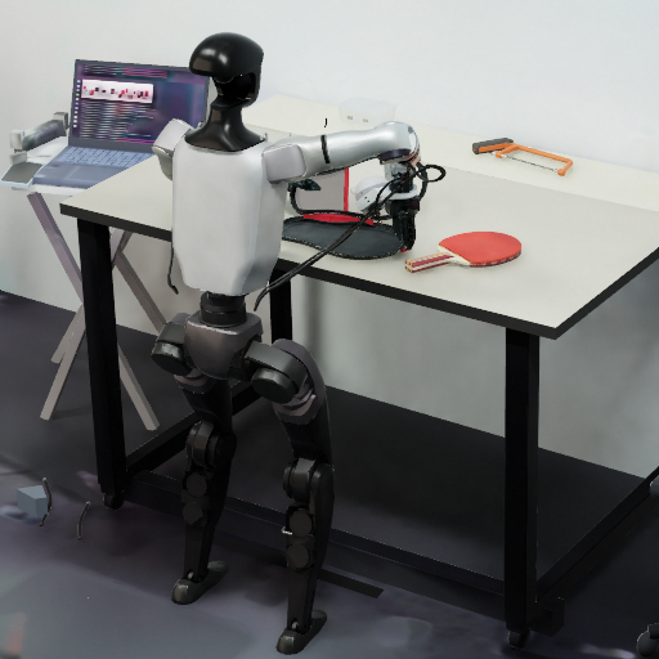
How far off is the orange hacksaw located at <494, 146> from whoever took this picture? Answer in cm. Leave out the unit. 491
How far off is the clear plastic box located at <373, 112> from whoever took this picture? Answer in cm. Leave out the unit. 506
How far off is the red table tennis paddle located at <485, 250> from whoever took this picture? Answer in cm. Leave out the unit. 437
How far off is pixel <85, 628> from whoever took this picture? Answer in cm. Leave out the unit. 458
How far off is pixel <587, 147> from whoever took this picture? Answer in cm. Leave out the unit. 486
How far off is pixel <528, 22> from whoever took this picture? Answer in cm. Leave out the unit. 484
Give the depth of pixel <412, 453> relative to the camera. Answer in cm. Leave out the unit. 524
